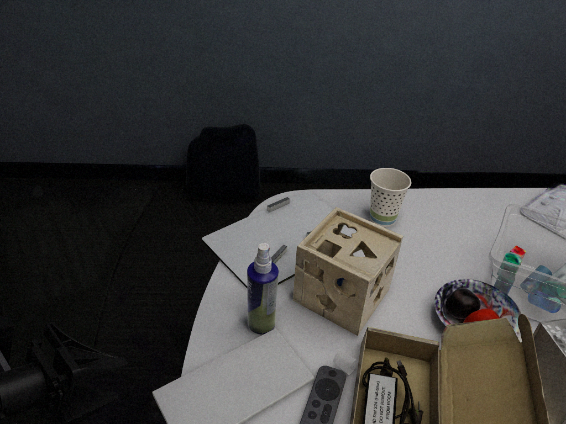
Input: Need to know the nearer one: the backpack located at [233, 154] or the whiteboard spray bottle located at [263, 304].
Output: the whiteboard spray bottle
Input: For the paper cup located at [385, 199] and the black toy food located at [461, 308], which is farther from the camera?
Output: the paper cup
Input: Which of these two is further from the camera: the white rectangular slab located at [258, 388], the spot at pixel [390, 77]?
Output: the spot at pixel [390, 77]
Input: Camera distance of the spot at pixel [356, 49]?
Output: around 83.7 inches
